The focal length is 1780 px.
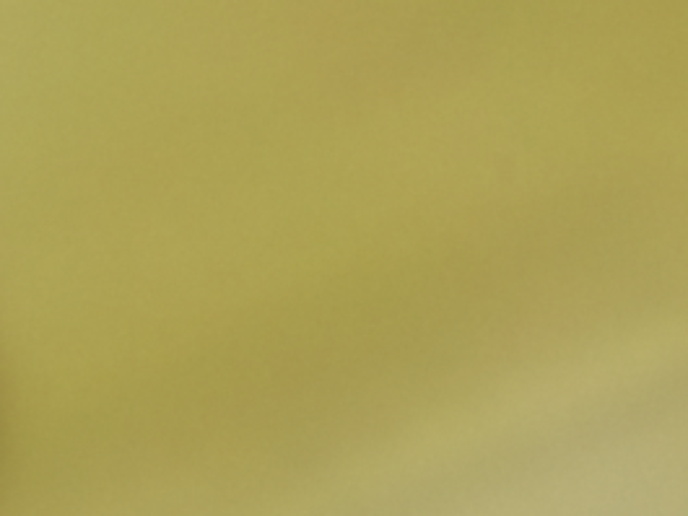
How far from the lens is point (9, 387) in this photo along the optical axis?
131 millimetres

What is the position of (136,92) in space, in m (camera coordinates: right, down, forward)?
(-0.015, -0.012, 0.137)

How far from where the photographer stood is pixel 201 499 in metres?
0.127

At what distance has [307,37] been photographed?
0.137 meters

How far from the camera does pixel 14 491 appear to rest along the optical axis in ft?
0.421

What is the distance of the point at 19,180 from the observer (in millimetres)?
135

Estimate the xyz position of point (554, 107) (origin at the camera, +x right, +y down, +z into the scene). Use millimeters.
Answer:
(16, -11, 134)

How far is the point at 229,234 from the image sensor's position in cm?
13.3

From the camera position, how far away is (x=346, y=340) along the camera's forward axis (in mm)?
130

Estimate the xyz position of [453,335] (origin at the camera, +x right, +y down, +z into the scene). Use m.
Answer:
(0.008, 0.006, 0.129)

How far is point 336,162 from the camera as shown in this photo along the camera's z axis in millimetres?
134

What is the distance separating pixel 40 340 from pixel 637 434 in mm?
43

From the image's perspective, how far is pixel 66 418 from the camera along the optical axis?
0.425 feet
